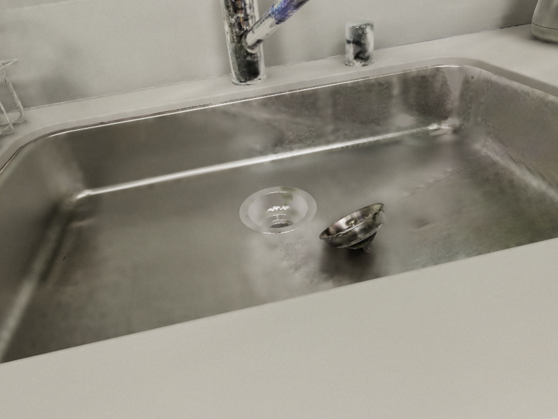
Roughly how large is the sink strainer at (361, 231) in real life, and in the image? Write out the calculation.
Actual size ≈ 7.0 cm
Edges: (330, 247), (385, 220)
Size in pixels = √((385 - 330)² + (247 - 220)²) = 61 px
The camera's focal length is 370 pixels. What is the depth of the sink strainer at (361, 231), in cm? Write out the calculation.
Depth = focal length × actual size / size in pixels = 370 × 7.0 / 61 = 42.5 cm
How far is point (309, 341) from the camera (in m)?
0.208
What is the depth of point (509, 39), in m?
0.664
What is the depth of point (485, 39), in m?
0.683
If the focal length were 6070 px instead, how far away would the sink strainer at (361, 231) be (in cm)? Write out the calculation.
Depth = focal length × actual size / size in pixels = 6070 × 7.0 / 61 = 696.6 cm
